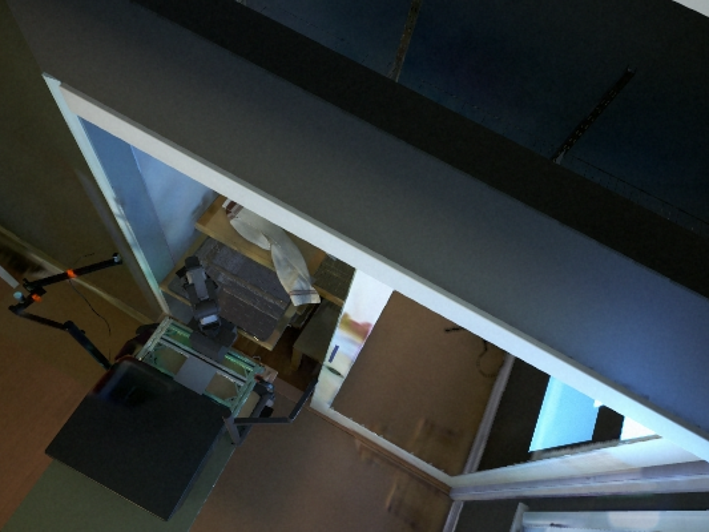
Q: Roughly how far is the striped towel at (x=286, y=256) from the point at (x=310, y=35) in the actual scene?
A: 0.93 metres.
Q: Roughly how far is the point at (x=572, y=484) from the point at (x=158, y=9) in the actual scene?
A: 1.89 metres.
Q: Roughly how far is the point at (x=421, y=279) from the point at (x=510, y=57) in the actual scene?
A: 0.78 metres.
